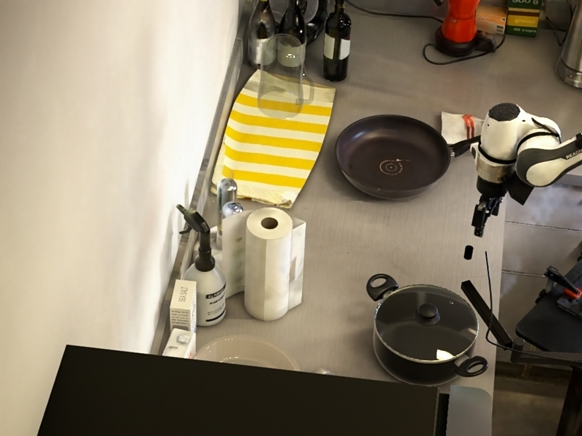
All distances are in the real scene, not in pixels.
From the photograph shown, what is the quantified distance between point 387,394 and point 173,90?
1149 millimetres

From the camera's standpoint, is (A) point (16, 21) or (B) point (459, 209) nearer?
(A) point (16, 21)

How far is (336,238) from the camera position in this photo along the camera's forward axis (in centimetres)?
421.0

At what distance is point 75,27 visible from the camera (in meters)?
2.568

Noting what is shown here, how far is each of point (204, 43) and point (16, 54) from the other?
5.982 feet

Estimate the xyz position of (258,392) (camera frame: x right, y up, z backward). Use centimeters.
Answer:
(-5.5, -29.3, -273.5)

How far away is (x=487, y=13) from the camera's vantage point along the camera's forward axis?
4.826m

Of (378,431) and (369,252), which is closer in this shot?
(378,431)

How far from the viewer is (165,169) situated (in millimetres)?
3655

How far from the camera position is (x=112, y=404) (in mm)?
2712

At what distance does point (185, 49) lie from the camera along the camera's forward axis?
3725mm

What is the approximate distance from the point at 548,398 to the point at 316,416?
8.156 ft

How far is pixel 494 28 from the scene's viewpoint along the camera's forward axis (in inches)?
190.82

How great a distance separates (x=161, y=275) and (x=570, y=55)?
1518mm

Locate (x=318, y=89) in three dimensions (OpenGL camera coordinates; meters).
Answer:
(0.078, 0.364, -4.636)

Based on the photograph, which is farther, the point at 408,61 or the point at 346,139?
the point at 408,61

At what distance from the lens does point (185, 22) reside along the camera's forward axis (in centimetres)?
367.5

